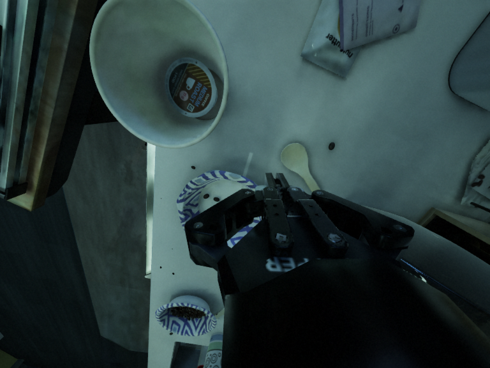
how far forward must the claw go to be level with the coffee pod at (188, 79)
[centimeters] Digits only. 2.1
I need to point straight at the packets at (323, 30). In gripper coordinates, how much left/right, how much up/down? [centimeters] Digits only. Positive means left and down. -5.4, -14.9
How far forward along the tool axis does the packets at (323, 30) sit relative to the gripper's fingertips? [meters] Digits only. 0.070
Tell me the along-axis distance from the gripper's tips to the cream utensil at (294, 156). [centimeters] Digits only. 7.5
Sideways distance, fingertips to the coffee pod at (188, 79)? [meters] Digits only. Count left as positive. 0.085
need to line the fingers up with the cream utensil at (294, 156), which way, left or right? right
